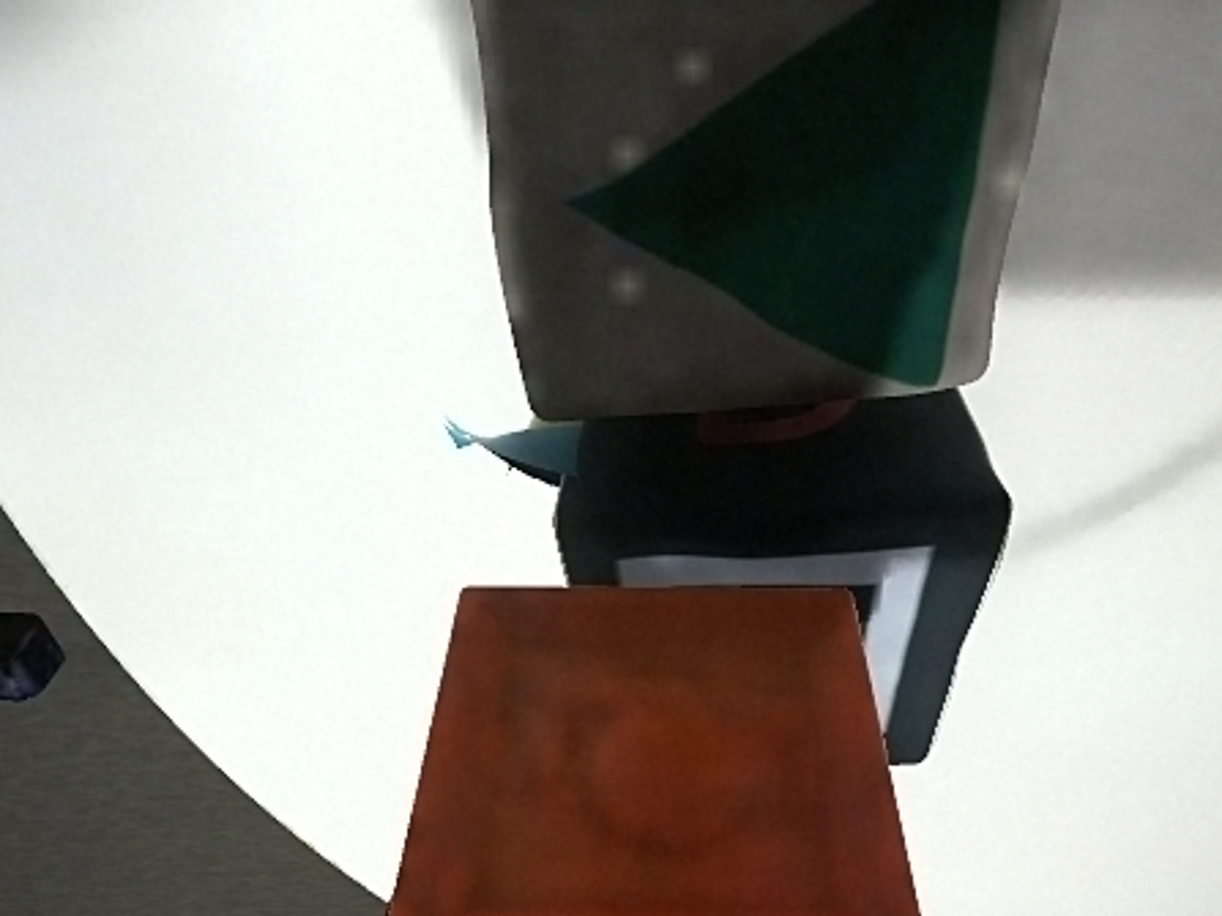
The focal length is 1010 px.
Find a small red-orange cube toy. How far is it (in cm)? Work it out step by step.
Position in the image: (591, 868)
Edge pixels: (410, 817), (898, 817)
Size in the image = 898 - 410 = 488 px
Actual size ≈ 5.2 cm
Depth = focal length * actual size / size in the image = 1010 * 5.2 / 488 = 10.8 cm
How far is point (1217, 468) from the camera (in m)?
0.27
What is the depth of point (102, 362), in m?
0.24
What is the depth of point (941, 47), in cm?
12.7
